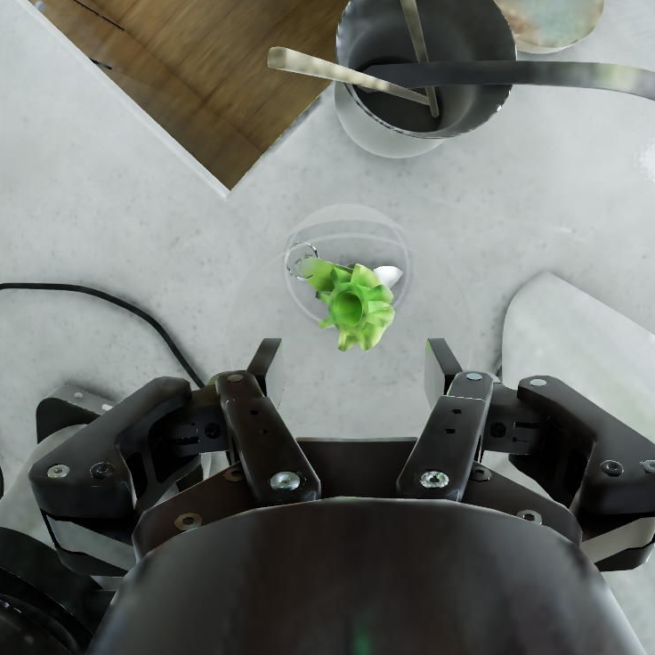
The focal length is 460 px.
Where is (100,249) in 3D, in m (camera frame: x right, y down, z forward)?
(-0.197, -0.063, 0.358)

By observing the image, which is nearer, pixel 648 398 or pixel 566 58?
pixel 648 398

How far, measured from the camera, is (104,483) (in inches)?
3.14

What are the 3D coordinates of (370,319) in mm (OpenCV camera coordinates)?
(28, -5, 295)

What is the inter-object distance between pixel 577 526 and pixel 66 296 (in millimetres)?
420

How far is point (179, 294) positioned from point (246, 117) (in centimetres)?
96.2

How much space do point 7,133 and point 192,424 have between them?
1.262 feet

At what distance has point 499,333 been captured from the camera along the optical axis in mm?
369

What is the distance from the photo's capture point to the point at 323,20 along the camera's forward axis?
105.7 cm

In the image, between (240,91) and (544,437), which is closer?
(544,437)

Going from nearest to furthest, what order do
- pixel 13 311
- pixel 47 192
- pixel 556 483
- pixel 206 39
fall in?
pixel 556 483 → pixel 47 192 → pixel 13 311 → pixel 206 39

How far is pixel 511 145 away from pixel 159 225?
0.290m

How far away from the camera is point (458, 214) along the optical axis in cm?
33.9

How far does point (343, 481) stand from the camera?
89mm

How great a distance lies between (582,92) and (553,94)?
0.093 ft

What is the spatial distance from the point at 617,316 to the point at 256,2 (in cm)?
125.0

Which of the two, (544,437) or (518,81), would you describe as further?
(518,81)

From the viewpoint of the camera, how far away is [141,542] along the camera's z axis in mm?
70

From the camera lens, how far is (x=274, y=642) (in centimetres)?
2.9

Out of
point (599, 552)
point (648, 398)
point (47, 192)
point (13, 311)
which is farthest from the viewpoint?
point (13, 311)

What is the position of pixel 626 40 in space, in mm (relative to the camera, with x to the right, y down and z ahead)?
(262, -244, 281)

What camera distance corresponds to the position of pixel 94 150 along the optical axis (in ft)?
1.087

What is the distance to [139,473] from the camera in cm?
10.9
